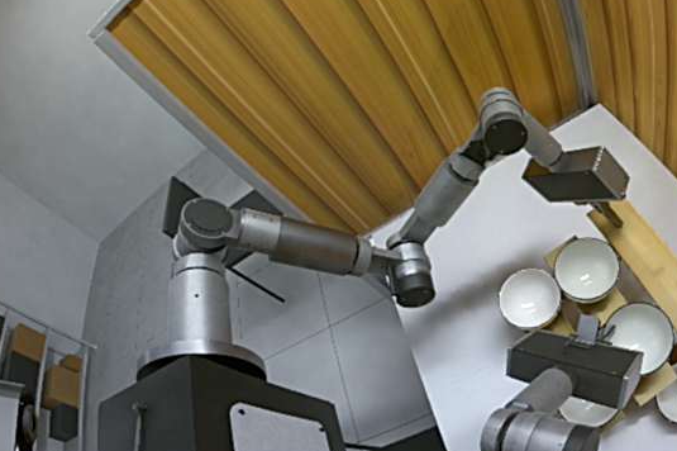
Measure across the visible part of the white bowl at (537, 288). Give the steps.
Physical size ≈ 11.2 cm
Edge pixels: (530, 268), (530, 329)
Size in the image = 329 − 268 = 61 px
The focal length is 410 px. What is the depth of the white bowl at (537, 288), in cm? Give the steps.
Distance from the camera = focal length × physical size ÷ size in the image = 410 × 11.2 ÷ 61 = 75.3 cm
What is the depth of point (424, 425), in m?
1.514
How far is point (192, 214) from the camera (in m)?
0.491
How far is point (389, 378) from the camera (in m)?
1.696
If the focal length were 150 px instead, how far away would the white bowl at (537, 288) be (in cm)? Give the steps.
Distance from the camera = focal length × physical size ÷ size in the image = 150 × 11.2 ÷ 61 = 27.5 cm
